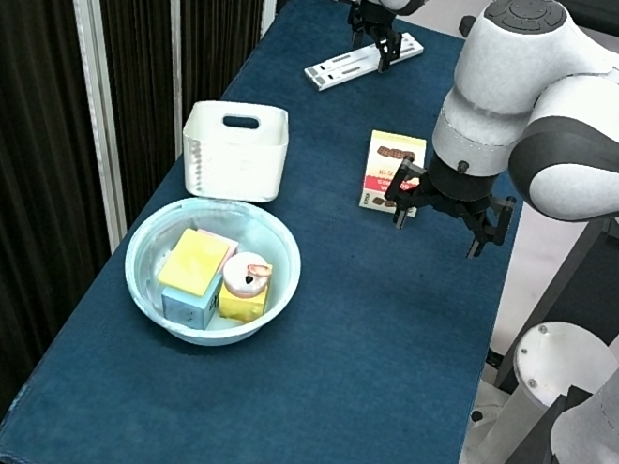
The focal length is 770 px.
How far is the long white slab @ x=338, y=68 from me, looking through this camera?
Approximately 157.3 centimetres
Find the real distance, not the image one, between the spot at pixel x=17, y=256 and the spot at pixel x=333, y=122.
Approximately 63.6 centimetres
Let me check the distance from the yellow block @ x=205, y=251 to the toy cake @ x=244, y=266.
Approximately 7.2 centimetres
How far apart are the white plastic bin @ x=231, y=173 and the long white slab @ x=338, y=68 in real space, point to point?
Approximately 49.2 centimetres
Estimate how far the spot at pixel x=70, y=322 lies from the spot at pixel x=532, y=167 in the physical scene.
Approximately 77.3 centimetres
